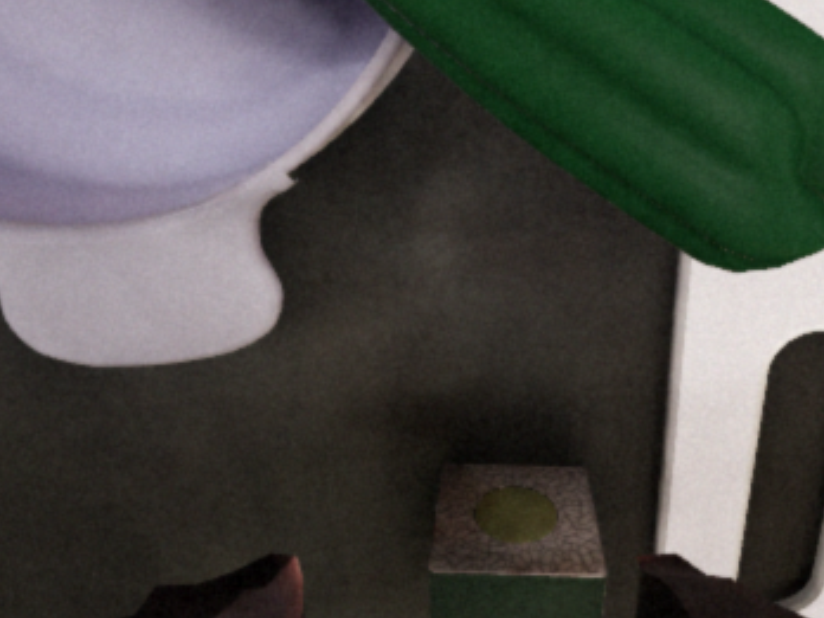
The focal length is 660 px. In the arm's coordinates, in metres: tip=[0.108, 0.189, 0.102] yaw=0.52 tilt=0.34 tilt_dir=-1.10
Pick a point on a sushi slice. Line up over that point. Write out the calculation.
Sushi slice: at (484, 583)
Spot straight below the gripper: (478, 409)
Offset right in the image ≈ 0.003 m
Offset up in the image ≈ -0.018 m
Image right, in the arm's axes = (cos(yaw), sin(yaw)) = (cos(0.52), sin(0.52)) = (0.868, 0.497)
Image up, in the arm's axes = (-sin(yaw), cos(yaw)) = (-0.497, 0.868)
Move = offset right · image right + offset up · image up = 0.003 · (0.868, 0.497) + (-0.018) · (-0.497, 0.868) = (0.012, -0.014) m
New position = tip + move = (0.108, 0.189) + (0.012, -0.014) = (0.120, 0.175) m
Length of the move = √(0.012² + (-0.014)²) = 0.018 m
Lined up to begin with (within 0.02 m)? 0.018 < 0.02, so yes
